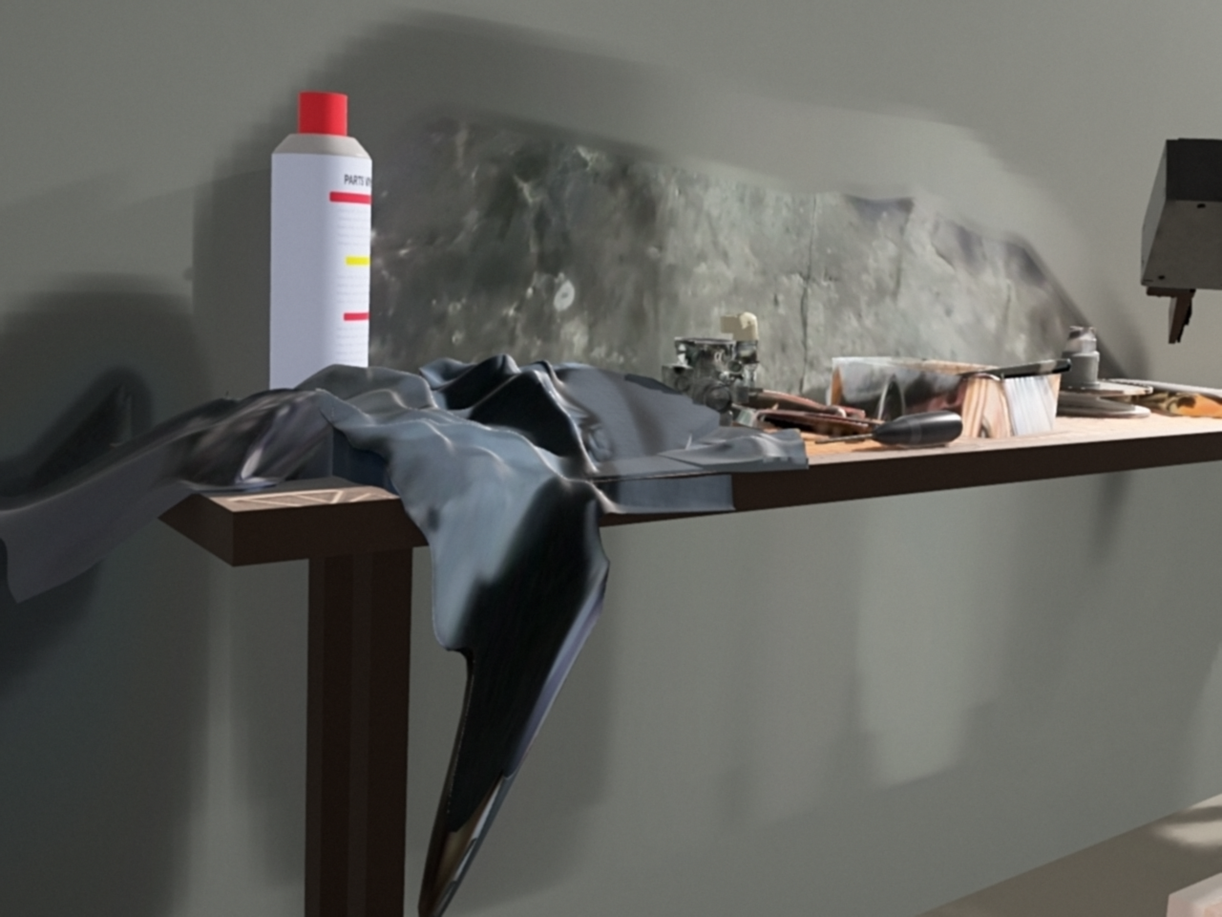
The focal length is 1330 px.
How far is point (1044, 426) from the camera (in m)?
1.197
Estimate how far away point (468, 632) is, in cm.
74.6
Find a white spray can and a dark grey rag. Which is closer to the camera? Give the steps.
White spray can: pixel (309, 217), depth ≈ 89.0 cm
Dark grey rag: pixel (158, 459), depth ≈ 78.3 cm
Depths: 78.3 < 89.0
Closer to the camera: dark grey rag
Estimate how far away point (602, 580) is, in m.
0.775
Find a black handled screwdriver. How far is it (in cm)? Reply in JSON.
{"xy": [915, 430], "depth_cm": 104.9}
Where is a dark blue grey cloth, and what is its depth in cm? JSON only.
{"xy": [442, 451], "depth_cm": 77.8}
